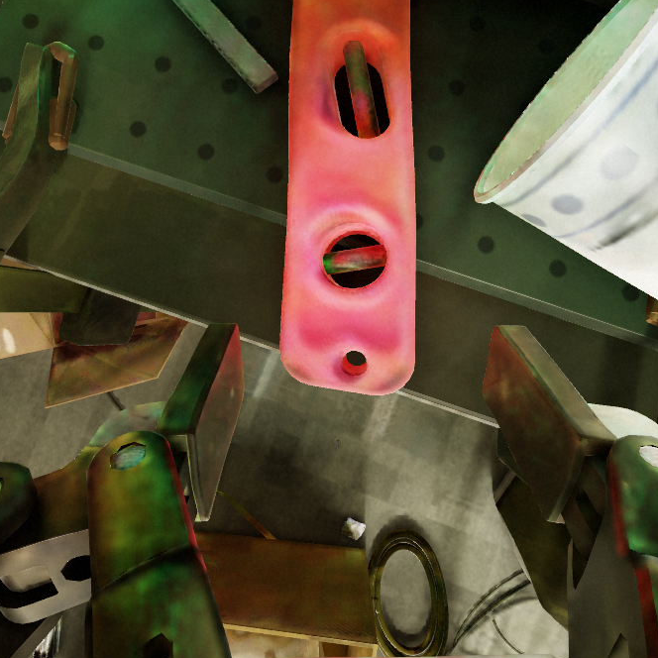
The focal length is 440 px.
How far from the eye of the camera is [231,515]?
0.947 m

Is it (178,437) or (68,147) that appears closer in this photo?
(178,437)

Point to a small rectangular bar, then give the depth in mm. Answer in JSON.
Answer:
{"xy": [218, 26], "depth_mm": 139}

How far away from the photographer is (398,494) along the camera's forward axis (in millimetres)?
945

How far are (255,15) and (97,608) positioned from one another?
171 millimetres

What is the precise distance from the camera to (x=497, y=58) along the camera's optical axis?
0.473ft

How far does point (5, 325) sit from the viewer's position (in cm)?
71.8

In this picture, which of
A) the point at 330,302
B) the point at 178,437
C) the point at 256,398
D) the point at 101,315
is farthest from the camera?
the point at 256,398

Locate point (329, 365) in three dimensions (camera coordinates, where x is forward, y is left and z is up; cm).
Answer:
(13.1, 0.0, -0.8)

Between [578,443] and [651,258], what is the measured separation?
56mm

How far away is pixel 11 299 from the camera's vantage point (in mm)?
161

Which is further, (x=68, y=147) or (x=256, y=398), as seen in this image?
(x=256, y=398)

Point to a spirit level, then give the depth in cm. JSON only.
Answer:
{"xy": [374, 9], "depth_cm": 12.6}

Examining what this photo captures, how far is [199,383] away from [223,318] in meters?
0.078

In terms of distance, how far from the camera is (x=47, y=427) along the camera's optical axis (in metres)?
0.938

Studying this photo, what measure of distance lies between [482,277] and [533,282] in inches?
0.69

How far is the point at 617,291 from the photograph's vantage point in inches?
5.84

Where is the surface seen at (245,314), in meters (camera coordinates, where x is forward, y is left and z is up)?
(0.161, 0.031, 0.008)

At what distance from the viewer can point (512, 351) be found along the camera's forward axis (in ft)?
0.319
